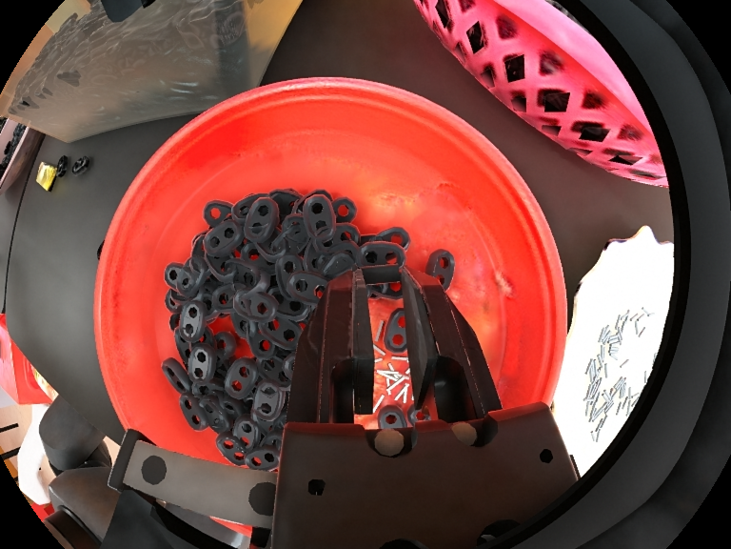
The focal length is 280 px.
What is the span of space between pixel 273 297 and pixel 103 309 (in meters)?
0.100

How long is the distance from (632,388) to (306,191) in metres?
0.257

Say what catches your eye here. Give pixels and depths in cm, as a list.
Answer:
- pink plastic basket (566, 61): 6.0 cm

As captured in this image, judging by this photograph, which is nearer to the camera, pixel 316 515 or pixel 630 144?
pixel 316 515

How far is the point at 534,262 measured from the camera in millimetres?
112

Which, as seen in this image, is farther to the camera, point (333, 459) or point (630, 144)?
point (630, 144)

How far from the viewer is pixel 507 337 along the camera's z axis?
0.407ft

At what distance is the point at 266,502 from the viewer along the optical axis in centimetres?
2.8

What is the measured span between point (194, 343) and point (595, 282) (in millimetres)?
207

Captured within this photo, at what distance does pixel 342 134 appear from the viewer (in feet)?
0.426

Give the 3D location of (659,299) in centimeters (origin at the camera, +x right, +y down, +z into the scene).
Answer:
(22.4, 1.9, 12.9)

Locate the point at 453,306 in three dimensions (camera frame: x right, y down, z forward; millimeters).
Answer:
(26, 9, 79)

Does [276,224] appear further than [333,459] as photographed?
Yes

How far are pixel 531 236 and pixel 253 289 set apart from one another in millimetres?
126

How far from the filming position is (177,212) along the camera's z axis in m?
0.126

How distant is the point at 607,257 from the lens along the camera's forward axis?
116 millimetres

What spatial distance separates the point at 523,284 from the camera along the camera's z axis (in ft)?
0.387

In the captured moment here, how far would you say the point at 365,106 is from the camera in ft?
0.382
